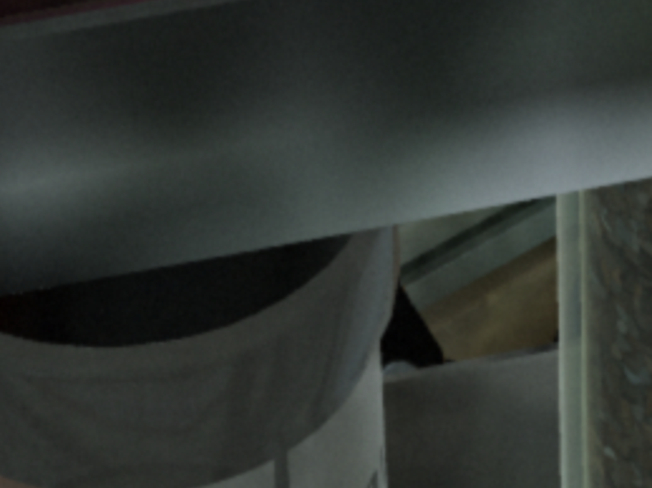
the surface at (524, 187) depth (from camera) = 429 mm
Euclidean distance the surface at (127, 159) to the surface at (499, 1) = 29 mm
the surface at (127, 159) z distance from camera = 418 mm
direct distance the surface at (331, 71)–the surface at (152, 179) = 15 mm
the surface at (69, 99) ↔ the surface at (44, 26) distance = 7 mm
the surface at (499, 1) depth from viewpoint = 416 mm
